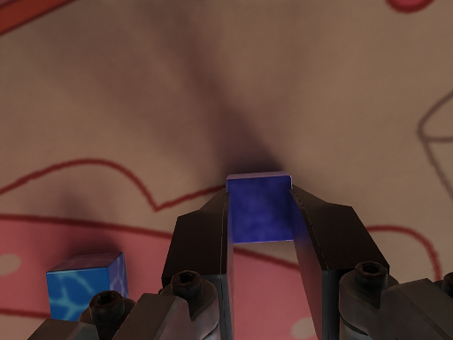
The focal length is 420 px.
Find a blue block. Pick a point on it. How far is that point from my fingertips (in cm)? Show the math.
Where the fingertips would meet: at (257, 193), depth ≈ 13.7 cm
Blue block: at (270, 216), depth ≈ 12.5 cm
Ahead = object depth - fingertip depth = 12.5 - 13.7 = -1.2 cm
Right of the fingertips ≈ 0.3 cm
Down from the fingertips ≈ 0.6 cm
Straight-line distance = √(ahead² + right² + down²) = √((-1.2)² + 0.3² + 0.6²) = 1.4 cm
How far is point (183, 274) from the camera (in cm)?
7.2
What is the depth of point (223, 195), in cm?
12.3
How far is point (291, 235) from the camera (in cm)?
12.6
